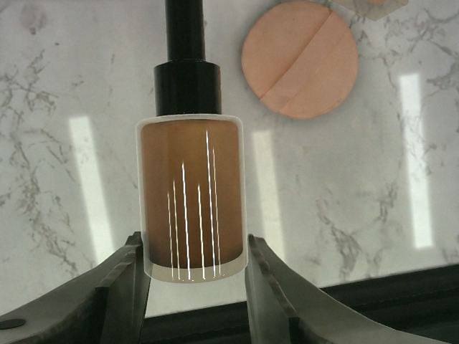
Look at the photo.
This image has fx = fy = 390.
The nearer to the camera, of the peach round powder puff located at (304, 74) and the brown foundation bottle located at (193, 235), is the brown foundation bottle.
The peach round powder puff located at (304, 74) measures 6.1 centimeters across.
